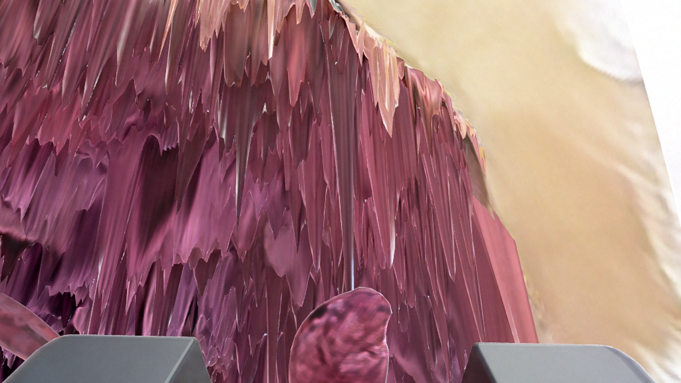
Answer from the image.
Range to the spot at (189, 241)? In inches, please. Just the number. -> 9.7
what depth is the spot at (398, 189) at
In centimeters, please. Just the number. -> 24.4
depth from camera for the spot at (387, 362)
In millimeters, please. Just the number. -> 135
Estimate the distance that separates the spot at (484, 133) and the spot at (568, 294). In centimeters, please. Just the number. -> 12.1
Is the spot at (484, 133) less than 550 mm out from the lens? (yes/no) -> Yes.
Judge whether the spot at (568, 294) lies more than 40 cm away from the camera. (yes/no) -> No.
